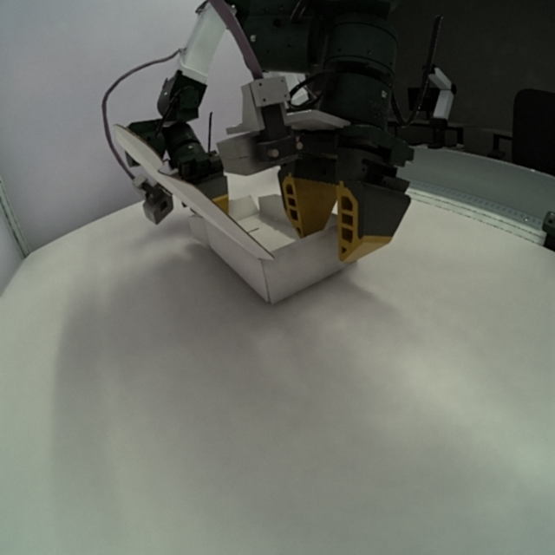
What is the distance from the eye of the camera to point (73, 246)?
48.5 cm

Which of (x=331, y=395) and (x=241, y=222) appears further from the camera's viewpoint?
(x=241, y=222)

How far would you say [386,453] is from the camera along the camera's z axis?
0.370ft

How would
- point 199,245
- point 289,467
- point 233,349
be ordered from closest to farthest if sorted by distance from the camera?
point 289,467
point 233,349
point 199,245

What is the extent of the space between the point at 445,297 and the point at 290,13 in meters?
0.262

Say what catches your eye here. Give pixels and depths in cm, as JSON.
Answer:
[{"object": "white cardboard box", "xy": [279, 269], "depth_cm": 21.6}]

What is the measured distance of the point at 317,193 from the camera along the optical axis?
9.28 inches

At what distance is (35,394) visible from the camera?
0.165 meters

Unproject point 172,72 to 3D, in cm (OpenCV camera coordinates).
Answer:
(-17.8, -34.7, 36.1)

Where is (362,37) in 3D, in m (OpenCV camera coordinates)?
(0.061, -0.174, 0.144)

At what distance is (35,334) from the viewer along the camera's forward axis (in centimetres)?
23.9

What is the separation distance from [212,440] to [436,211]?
37.8cm

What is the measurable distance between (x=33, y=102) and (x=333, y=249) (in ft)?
2.794

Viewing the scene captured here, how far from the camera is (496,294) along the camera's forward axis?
0.613 ft

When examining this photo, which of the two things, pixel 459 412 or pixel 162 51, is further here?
pixel 162 51

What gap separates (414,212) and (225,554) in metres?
0.398

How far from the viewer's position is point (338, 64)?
166 millimetres

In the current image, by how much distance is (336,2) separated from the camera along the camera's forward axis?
0.134 m
